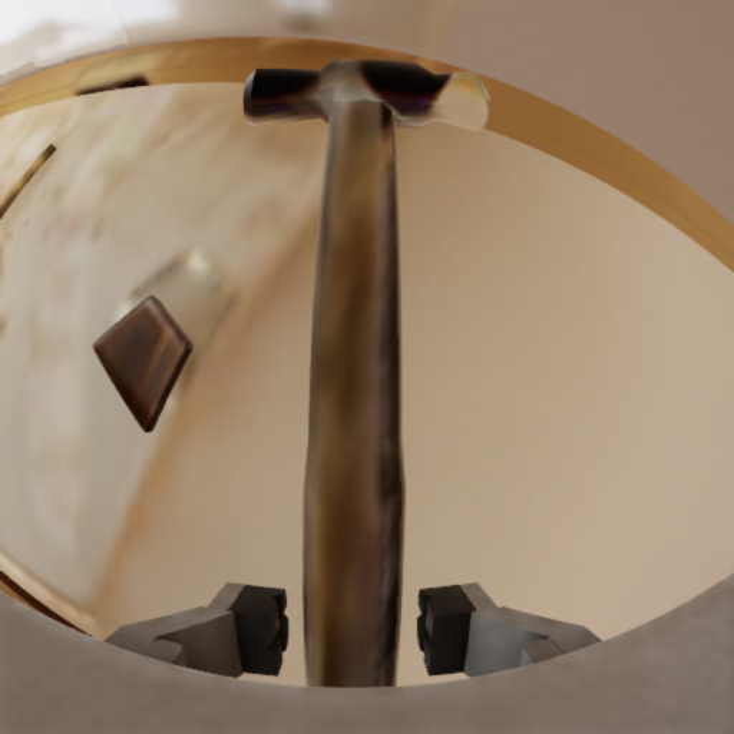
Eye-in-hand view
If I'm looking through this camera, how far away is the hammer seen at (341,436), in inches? 2.8 in.
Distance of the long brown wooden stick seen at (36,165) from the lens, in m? Around 0.136 m.
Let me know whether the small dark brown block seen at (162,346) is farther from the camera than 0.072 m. yep
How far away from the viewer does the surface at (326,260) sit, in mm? About 77 mm from the camera.
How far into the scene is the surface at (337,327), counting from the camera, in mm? It's about 73 mm away.
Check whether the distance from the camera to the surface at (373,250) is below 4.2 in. yep
